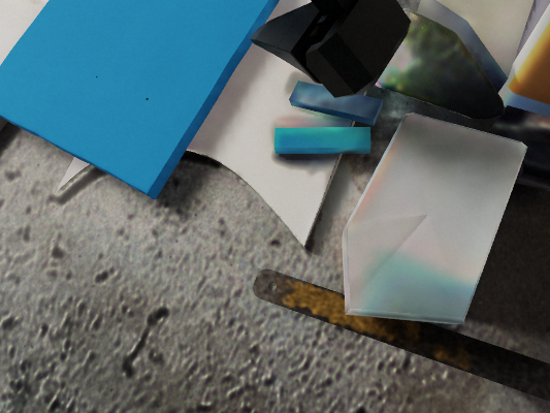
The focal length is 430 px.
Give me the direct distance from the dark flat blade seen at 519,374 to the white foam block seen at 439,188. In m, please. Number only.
0.137
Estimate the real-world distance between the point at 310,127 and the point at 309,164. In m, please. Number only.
0.029
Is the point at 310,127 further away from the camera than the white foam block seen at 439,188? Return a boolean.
True
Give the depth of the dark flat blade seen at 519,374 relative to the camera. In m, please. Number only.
0.282
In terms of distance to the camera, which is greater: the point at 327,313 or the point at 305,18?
point at 327,313
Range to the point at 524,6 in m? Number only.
0.323
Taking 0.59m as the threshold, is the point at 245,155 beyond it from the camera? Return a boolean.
False
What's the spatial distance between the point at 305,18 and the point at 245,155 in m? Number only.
0.127
